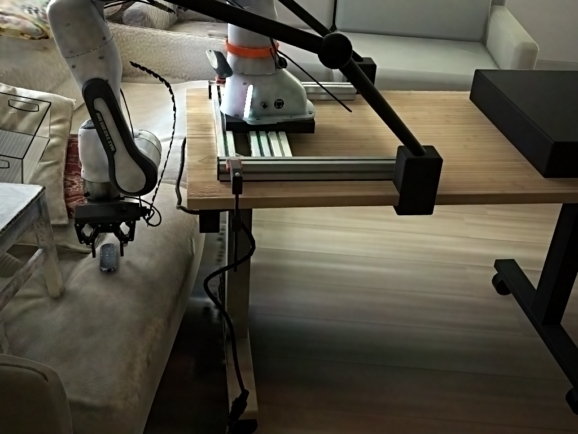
The z-distance from the camera to the dark remote at (106, 256) is 1.7 meters.
Between pixel (43, 176) and the white chair at (17, 214), the one closer to the camera is the white chair at (17, 214).
The distance from the camera to the hanging cord at (236, 363) is 1.5 meters.
The direct distance between the white chair at (17, 214) and the hanging cord at (236, 363) works out to 0.6 meters.
